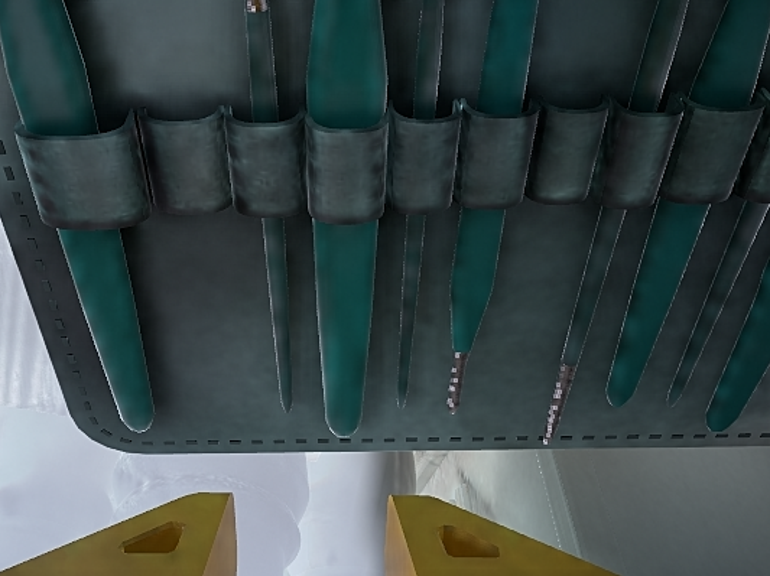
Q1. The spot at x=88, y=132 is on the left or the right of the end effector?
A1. left

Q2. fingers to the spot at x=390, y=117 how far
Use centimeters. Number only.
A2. 4.8

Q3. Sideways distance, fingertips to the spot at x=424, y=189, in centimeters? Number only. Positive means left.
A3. -1.4

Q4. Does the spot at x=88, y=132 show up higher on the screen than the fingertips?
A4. yes

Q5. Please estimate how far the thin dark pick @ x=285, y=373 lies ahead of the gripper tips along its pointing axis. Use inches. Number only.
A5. 1.2

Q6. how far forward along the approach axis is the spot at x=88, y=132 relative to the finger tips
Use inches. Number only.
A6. 0.9

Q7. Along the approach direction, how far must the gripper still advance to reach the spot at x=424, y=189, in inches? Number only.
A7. 0.9

